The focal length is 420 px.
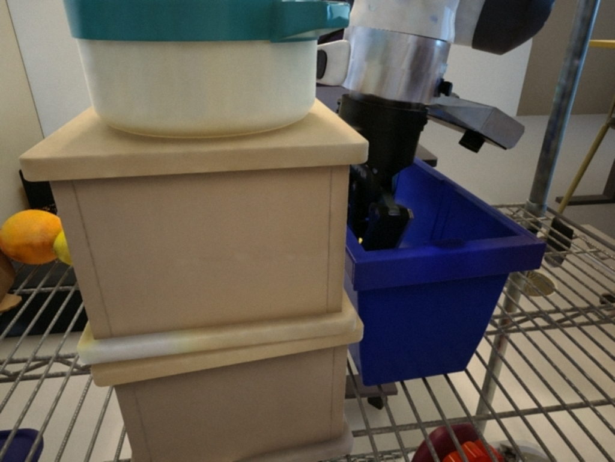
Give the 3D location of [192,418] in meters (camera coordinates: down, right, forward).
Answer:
(0.113, -0.069, 0.255)

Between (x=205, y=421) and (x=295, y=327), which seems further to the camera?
(x=205, y=421)

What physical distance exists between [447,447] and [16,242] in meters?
0.706

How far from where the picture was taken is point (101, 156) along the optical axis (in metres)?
0.176

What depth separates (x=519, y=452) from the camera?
0.299 m

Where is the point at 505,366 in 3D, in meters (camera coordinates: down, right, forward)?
(0.432, 0.631, 1.350)

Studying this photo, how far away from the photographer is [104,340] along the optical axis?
22.3cm

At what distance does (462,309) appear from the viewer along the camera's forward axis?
323mm

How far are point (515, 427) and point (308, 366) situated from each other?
1.145 meters

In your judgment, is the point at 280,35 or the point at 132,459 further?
the point at 132,459

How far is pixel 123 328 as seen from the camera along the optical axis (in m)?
0.223

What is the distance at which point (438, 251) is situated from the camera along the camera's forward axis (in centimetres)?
27.9

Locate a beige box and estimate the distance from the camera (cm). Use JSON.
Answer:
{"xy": [198, 222], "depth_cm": 20.5}

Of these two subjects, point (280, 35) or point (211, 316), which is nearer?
point (280, 35)

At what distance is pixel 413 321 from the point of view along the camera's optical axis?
12.55 inches

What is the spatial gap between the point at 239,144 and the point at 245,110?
0.052ft

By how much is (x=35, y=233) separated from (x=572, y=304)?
0.608 metres

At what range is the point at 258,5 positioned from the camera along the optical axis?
0.572ft
